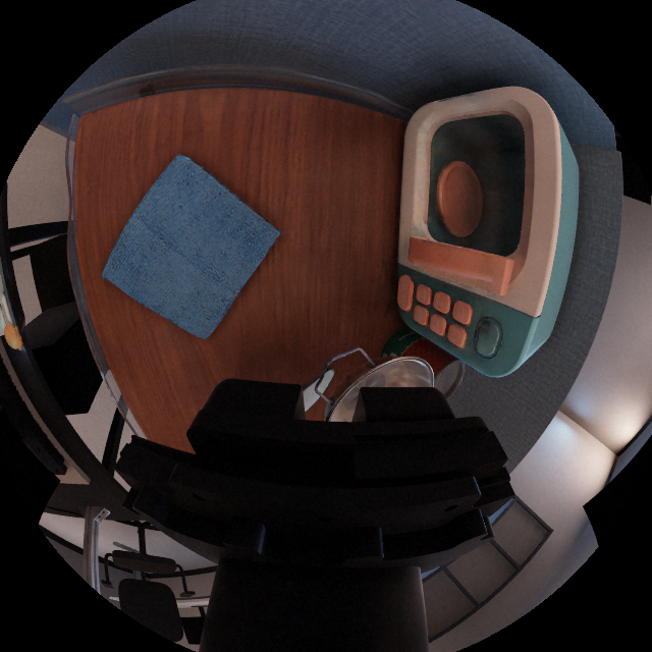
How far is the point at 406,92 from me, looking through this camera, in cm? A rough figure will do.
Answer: The point at 406,92 sits about 15cm away.
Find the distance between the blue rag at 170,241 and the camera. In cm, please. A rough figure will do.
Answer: 14cm, roughly.
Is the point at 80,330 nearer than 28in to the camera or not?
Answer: Yes.
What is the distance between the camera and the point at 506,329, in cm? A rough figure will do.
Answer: Maybe 14cm.
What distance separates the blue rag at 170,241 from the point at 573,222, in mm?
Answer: That's roughly 315mm.
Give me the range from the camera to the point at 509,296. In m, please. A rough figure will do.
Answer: Somewhere near 0.13m.
